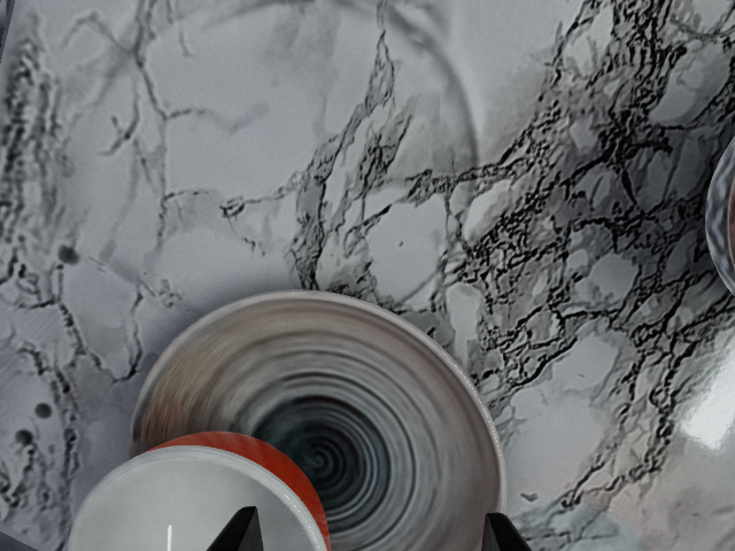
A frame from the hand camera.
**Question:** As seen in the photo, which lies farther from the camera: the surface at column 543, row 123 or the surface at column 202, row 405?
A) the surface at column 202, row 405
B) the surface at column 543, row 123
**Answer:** A

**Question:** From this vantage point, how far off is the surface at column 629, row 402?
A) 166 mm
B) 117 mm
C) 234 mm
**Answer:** C

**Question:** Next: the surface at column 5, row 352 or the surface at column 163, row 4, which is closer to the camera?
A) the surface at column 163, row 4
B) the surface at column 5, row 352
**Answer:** A

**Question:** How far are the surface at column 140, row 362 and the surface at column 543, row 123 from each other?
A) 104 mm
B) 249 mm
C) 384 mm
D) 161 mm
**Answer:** B

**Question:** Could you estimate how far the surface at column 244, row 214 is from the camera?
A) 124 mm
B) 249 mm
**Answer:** B

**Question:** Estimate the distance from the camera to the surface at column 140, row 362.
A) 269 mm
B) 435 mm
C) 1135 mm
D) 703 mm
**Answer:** A

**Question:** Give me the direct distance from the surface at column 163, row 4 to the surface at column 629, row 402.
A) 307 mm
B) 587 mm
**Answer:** A

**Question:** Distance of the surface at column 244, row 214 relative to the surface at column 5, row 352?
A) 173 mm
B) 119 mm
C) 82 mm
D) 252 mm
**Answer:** A

